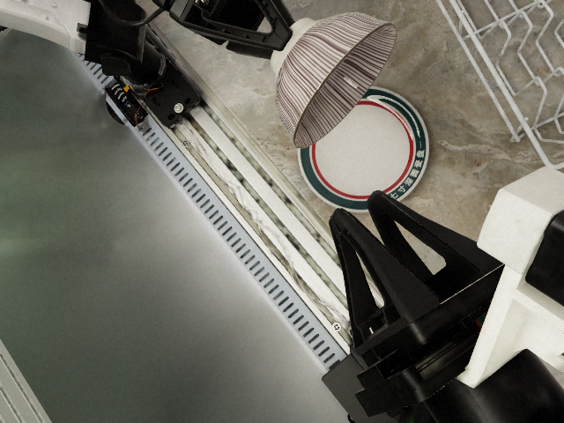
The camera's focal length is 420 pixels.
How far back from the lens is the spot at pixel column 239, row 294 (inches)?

23.8 in

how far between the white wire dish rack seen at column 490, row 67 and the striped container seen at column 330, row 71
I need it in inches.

11.2 in

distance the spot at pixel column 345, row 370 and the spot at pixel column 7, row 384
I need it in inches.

21.3 in

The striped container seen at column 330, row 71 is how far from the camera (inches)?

10.4 in

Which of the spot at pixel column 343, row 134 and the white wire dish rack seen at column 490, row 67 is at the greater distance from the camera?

the spot at pixel column 343, row 134

